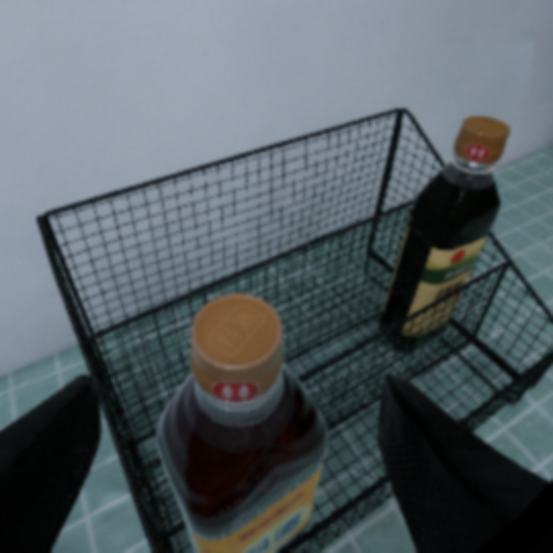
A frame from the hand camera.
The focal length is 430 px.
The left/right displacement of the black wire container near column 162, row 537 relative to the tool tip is 0.064 metres left.
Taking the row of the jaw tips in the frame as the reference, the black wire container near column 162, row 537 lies below it.
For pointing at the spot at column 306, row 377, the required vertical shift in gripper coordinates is down.
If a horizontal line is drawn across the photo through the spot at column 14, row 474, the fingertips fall above it.
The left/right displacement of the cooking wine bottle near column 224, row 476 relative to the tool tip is 0.007 metres left.
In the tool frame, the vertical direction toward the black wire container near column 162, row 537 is down.
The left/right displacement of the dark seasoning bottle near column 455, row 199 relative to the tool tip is 0.156 metres right.
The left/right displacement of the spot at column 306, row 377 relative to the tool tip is 0.039 metres right.
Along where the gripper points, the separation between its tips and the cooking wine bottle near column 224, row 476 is 0.029 metres.
